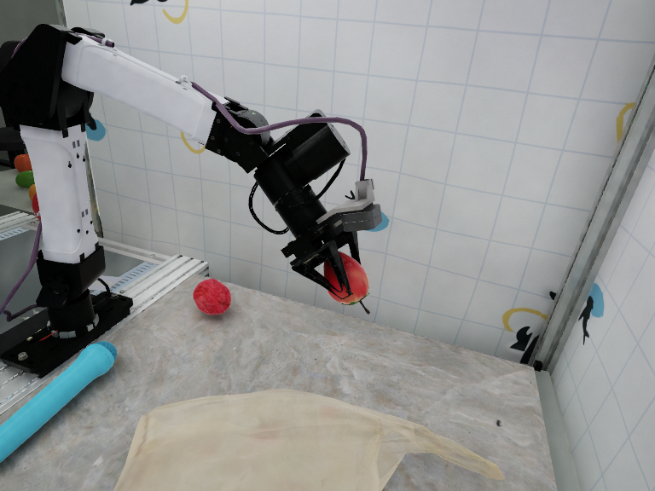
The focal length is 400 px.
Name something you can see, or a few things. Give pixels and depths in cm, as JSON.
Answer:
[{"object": "light blue tapered cylinder", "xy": [31, 413], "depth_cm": 49.3}, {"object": "red tapered fruit", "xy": [361, 279], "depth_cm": 53.2}, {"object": "pink red round fruit", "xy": [217, 300], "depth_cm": 72.3}]

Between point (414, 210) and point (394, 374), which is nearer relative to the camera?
point (394, 374)

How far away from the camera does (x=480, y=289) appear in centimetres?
74.2

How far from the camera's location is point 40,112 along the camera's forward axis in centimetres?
47.2

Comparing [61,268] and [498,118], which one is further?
[498,118]

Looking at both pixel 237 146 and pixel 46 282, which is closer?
pixel 237 146

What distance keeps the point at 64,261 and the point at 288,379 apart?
376mm

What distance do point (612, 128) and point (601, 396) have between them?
1.247ft

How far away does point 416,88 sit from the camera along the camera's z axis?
0.646 metres

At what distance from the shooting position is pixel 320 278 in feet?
1.730

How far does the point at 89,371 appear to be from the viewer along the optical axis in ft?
1.849

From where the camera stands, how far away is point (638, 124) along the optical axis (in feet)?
1.768

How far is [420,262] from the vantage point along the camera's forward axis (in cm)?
76.1

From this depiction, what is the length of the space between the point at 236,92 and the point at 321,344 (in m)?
0.495

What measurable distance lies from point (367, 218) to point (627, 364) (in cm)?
36.8

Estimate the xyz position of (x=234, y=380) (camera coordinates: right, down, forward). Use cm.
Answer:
(-14.3, 20.9, 61.5)

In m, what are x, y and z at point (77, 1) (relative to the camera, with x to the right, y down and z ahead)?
(-0.495, -0.483, 0.786)

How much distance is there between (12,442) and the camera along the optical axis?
468mm
